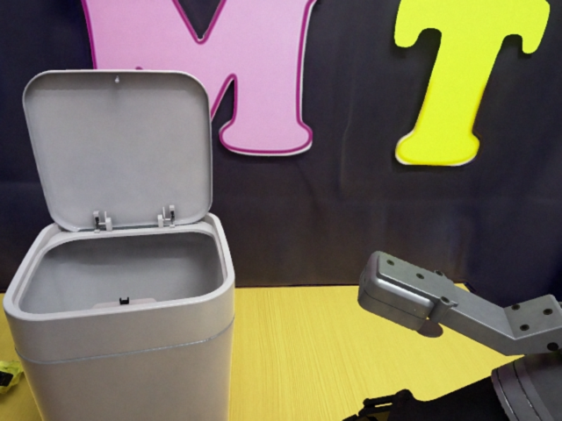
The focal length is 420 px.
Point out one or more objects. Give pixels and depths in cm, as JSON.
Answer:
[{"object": "grey garbage bin", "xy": [106, 147], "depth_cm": 51.3}]

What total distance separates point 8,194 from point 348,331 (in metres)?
0.660

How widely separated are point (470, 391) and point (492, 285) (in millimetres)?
794

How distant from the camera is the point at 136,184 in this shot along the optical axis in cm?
54.5

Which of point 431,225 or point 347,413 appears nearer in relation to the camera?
point 347,413

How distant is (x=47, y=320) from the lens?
1.214 feet

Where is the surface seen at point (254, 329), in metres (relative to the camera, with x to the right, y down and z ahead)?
(-0.051, 0.228, 0.811)

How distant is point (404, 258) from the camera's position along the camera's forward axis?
0.924 m

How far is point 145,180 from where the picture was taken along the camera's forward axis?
0.545 m

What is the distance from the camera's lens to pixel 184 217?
23.01 inches

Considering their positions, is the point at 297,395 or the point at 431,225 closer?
the point at 297,395

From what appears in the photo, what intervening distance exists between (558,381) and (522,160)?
2.334 ft

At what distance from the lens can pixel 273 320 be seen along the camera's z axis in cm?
83.7

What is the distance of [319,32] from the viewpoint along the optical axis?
637 mm

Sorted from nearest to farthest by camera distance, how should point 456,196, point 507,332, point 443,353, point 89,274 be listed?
1. point 507,332
2. point 89,274
3. point 443,353
4. point 456,196

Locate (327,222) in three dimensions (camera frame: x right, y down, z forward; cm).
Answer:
(9.1, 2.3, 83.7)

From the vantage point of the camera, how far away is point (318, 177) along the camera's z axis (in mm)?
767

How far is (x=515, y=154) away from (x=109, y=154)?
744mm
